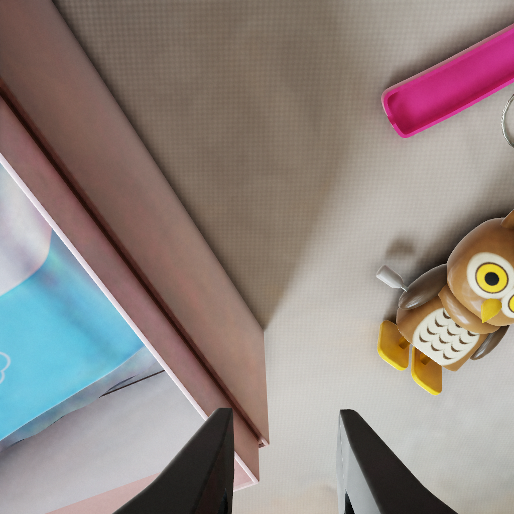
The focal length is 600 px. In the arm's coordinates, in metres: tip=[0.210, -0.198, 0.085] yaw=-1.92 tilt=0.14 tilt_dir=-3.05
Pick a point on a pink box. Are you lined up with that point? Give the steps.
Pink box: at (225, 327)
Going straight down, the gripper lands at: (266, 198)
Gap right in the picture ≈ -0.014 m
Gap up in the picture ≈ -0.031 m
Picture right, in the arm's axes = (cos(yaw), sin(yaw)) = (cos(-1.92), sin(-1.92)) = (-0.342, -0.940)
Picture up, in the arm's axes = (-sin(yaw), cos(yaw)) = (0.940, -0.342)
Move = gap right × picture right + gap up × picture up = -0.014 × (-0.342, -0.940) + (-0.031) × (0.940, -0.342) = (-0.024, 0.024) m
New position = tip + move = (0.210, -0.198) + (-0.024, 0.024) = (0.186, -0.174) m
Length of the move = √((-0.024)² + 0.024²) = 0.034 m
Lined up (within 0.02 m)? 0.034 ≥ 0.02, so no
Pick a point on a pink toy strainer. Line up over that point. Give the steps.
Pink toy strainer: at (470, 68)
Going straight down, the gripper lands at: (266, 198)
Gap right in the picture ≈ 0.061 m
Gap up in the picture ≈ 0.041 m
Picture right, in the arm's axes = (cos(yaw), sin(yaw)) = (cos(-1.92), sin(-1.92)) = (-0.342, -0.940)
Picture up, in the arm's axes = (-sin(yaw), cos(yaw)) = (0.940, -0.342)
Move = gap right × picture right + gap up × picture up = 0.061 × (-0.342, -0.940) + 0.041 × (0.940, -0.342) = (0.018, -0.071) m
New position = tip + move = (0.210, -0.198) + (0.018, -0.071) = (0.228, -0.269) m
Length of the move = √(0.018² + (-0.071)²) = 0.073 m
Already lined up (within 0.02 m)? 0.073 ≥ 0.02, so no
